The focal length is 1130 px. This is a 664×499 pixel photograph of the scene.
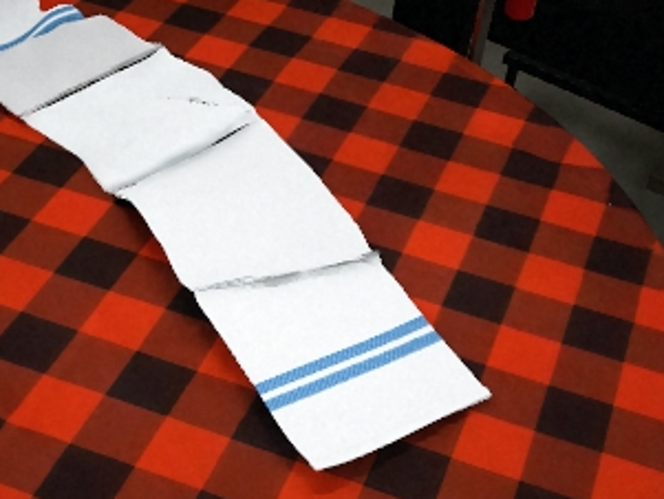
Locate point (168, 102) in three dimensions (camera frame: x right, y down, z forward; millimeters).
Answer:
(-123, -111, 848)

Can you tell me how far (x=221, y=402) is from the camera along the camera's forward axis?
26.10 inches

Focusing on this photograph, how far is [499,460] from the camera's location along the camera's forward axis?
2.145 ft

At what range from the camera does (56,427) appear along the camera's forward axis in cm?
63.5

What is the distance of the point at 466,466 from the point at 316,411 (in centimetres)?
9.2

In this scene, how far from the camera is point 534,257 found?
0.796 m

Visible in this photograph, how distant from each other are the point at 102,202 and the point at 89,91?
0.133 meters

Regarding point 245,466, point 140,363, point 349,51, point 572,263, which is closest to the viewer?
point 245,466

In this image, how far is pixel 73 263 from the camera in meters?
0.739

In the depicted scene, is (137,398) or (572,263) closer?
(137,398)

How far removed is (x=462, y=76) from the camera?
0.967 meters

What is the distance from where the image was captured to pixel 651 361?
0.730m

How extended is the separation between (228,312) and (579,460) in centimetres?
22.6

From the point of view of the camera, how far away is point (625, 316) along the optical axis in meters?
0.759

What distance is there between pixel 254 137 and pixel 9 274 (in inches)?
8.59

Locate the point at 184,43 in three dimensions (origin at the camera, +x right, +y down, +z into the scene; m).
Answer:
(-0.126, -0.176, 0.961)

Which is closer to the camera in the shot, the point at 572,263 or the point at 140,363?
the point at 140,363
